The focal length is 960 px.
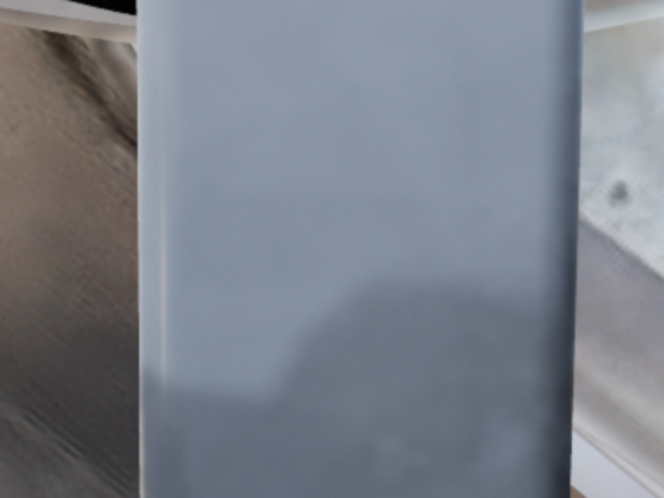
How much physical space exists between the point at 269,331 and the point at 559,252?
18mm

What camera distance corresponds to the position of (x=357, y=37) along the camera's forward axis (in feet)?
0.184

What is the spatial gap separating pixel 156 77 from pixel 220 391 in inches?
0.75

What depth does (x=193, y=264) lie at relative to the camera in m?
0.058

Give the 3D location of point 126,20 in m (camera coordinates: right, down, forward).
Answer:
(-0.023, -0.025, 0.106)

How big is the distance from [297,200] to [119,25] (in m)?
0.063

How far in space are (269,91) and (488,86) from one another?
0.013 m

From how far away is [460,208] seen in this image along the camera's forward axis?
5.7 cm

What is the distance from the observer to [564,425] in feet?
0.193

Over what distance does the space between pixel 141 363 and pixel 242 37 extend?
0.068 ft

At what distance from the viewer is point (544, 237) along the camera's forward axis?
0.057 metres

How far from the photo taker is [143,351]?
60 millimetres

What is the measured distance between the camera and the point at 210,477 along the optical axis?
0.059m

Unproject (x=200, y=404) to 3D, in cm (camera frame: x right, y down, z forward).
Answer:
(-0.8, 0.9, 5.8)

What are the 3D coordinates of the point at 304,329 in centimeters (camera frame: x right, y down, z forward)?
(-0.2, 0.5, 5.8)

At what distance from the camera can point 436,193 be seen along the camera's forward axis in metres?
0.057

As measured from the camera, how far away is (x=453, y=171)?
0.057 m
